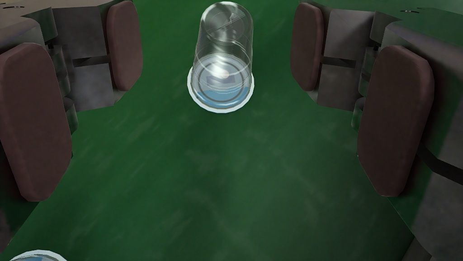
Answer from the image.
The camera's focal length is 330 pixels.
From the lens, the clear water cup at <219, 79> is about 25.4 cm away.
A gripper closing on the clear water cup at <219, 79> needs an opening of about 4.5 cm.
